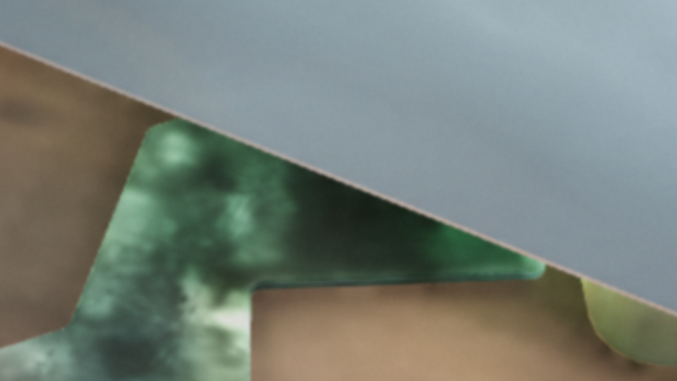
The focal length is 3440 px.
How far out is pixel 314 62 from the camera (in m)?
0.342

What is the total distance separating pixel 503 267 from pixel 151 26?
0.110 metres

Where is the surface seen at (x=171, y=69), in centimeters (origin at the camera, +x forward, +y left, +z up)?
(35.2, 1.7, 1.2)

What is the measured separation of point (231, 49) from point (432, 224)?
0.108 meters

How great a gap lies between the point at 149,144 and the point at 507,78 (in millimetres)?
128

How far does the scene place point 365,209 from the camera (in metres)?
0.450

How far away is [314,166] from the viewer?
35.9 cm

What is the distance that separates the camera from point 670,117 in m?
0.330

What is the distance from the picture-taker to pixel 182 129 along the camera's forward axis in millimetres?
458

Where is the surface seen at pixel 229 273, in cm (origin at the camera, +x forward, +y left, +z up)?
(44.1, 1.4, -1.1)

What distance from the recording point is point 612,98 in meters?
0.331

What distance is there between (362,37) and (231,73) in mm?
19

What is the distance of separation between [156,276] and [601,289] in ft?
0.185

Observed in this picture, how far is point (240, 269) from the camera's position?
441 mm

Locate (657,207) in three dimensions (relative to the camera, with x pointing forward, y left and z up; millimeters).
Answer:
(344, -32, -2)

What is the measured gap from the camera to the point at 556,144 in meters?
0.340

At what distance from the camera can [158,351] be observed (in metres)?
0.430

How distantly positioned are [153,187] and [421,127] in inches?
4.29
